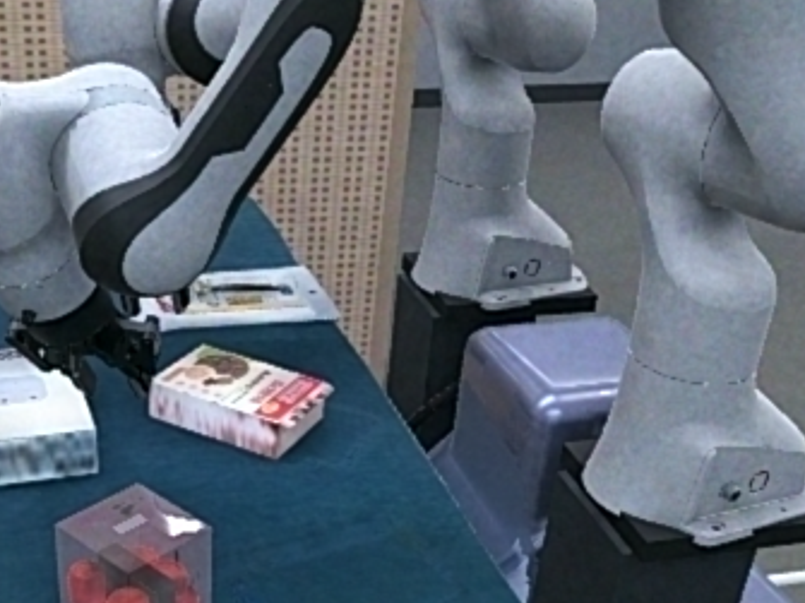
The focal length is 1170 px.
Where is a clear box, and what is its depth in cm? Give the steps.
Location: (157, 589)
Opposite edges: (60, 583), (211, 583)
Apparent size = 211 − 60 = 151 px
Actual size ≈ 11.4 cm
Depth = focal length × actual size / apparent size = 1170 × 11.4 / 151 = 88.3 cm
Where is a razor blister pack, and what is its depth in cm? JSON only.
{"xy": [253, 289], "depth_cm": 145.5}
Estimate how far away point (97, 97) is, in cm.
80.0
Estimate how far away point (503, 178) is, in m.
1.393
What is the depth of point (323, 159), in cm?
214.3
